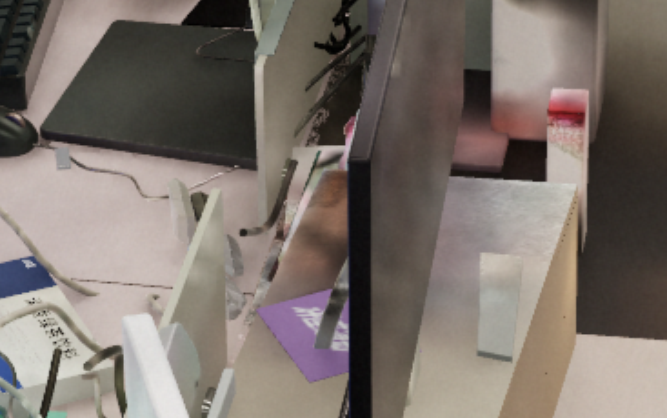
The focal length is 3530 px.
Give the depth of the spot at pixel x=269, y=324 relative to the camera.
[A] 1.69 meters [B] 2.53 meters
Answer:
[B]
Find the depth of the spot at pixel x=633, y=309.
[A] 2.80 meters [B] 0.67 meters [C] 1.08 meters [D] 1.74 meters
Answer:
[A]
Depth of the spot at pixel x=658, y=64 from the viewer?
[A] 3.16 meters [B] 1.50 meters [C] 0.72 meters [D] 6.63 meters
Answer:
[A]
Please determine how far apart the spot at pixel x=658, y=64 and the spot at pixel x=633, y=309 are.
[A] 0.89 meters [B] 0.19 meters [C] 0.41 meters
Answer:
[C]
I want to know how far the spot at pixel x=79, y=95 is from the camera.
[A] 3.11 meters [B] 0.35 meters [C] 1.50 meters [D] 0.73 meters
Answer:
[A]
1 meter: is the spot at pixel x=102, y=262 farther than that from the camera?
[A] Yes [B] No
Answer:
[A]
